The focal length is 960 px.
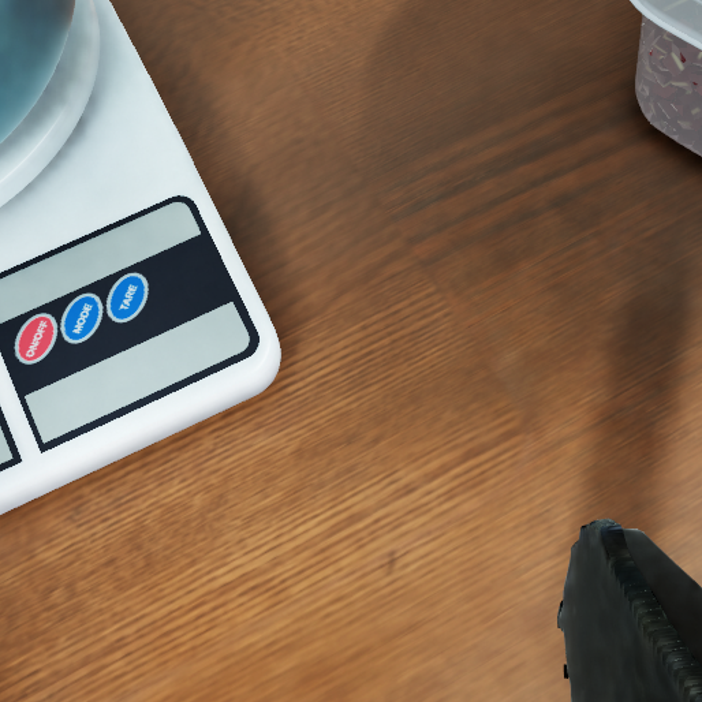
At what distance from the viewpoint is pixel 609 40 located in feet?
1.083

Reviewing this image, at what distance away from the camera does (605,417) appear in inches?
10.78

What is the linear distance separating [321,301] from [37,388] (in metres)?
0.088

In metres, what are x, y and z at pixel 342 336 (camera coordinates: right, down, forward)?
(-0.003, -0.004, 0.289)

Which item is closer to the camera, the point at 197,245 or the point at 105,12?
the point at 197,245

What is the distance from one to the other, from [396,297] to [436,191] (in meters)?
0.040

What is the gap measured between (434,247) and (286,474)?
0.085 metres

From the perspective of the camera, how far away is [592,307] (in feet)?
0.946

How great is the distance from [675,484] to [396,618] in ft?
0.277

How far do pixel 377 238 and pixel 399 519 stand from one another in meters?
0.091

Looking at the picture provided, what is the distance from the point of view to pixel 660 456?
0.879 feet

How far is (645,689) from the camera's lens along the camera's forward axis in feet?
0.253

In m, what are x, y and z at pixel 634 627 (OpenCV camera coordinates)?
(0.023, 0.023, 0.080)

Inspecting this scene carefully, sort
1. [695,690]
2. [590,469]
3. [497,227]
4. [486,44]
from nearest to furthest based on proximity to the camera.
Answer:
[695,690], [590,469], [497,227], [486,44]

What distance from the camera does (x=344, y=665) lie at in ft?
0.817

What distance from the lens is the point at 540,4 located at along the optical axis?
0.339 metres

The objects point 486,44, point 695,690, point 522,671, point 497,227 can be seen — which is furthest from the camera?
point 486,44

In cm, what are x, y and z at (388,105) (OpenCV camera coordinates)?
(1.3, -8.2, 32.4)

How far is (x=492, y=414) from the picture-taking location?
276mm

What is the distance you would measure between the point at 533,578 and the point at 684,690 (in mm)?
191

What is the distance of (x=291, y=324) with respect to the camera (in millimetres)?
292

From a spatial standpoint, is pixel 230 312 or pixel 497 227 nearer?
pixel 230 312

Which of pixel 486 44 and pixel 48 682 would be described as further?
pixel 486 44
